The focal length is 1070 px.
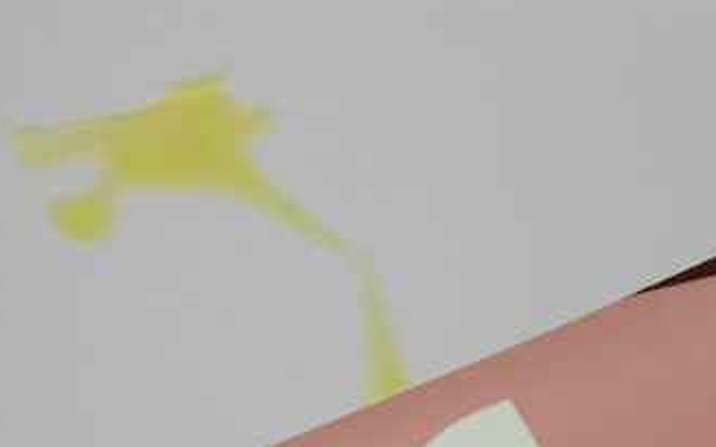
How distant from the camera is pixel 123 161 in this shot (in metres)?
0.165

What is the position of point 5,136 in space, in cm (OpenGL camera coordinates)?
(-5.4, 1.3, -16.8)

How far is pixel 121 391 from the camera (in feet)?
0.442

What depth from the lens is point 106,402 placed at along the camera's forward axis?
5.26 inches

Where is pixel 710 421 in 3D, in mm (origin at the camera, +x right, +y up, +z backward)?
(55, -31, -163)

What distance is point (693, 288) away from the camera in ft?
0.615

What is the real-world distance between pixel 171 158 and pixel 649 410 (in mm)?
84

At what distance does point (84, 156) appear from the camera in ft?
0.544

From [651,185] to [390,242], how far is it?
0.138ft

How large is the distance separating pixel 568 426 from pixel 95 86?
0.093 meters

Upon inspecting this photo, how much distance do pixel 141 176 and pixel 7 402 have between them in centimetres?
4.3

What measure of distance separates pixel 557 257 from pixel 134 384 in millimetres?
62

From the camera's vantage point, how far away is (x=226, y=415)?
13.3 centimetres

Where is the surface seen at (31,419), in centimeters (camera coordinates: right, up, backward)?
(-4.0, -2.4, -13.1)

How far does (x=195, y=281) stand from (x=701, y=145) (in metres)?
0.082

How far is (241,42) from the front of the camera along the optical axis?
18.7 centimetres

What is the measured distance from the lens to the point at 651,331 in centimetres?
17.9

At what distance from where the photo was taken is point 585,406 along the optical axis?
165 mm
